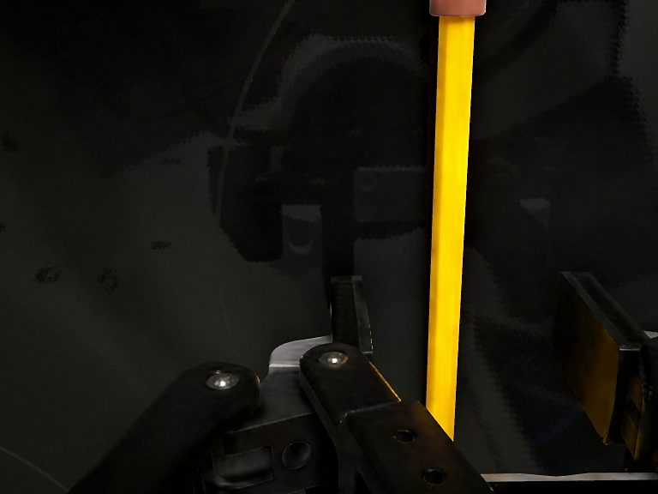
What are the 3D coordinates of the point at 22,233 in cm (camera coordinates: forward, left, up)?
(17.6, 7.3, 0.3)

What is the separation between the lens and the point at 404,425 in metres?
0.099

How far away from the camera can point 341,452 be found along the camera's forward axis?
105 mm

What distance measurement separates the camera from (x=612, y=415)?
0.452 ft

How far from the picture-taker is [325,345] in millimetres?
129

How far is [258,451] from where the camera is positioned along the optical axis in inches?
4.77

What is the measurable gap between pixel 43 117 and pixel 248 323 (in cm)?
6.9

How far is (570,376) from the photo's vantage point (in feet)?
0.528

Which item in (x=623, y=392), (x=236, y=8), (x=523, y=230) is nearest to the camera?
(x=623, y=392)

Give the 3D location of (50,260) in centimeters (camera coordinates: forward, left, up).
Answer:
(17.8, 6.8, -0.3)

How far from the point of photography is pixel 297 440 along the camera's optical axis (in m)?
0.121

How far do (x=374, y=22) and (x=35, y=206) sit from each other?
0.090 meters

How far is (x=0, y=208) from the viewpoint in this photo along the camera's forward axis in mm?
173

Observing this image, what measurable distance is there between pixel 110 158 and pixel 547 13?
10.4 cm

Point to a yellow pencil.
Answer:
[458,57]

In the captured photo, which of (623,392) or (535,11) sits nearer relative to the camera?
(623,392)

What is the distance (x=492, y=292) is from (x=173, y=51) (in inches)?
3.79
